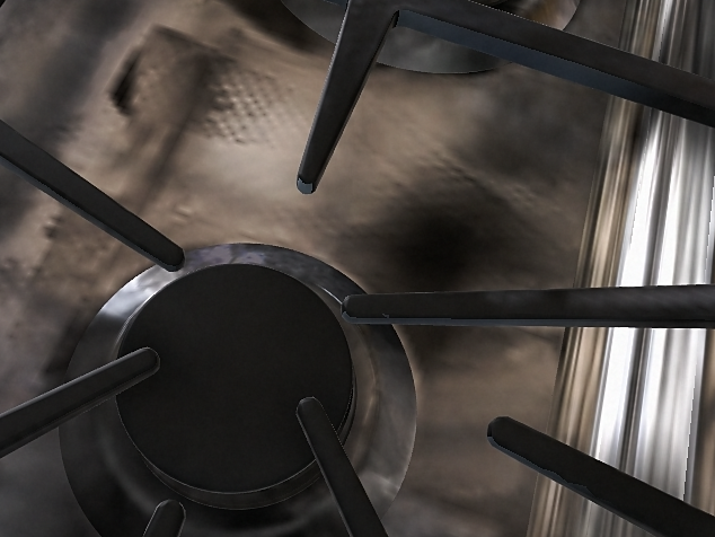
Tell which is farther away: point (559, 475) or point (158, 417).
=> Point (158, 417)
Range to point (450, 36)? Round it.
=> Roughly 0.21 metres
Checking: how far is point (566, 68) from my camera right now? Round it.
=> Roughly 0.21 metres
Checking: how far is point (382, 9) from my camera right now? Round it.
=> Roughly 0.20 metres
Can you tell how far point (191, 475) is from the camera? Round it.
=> Roughly 0.17 metres
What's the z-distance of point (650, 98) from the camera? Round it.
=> Roughly 0.21 metres
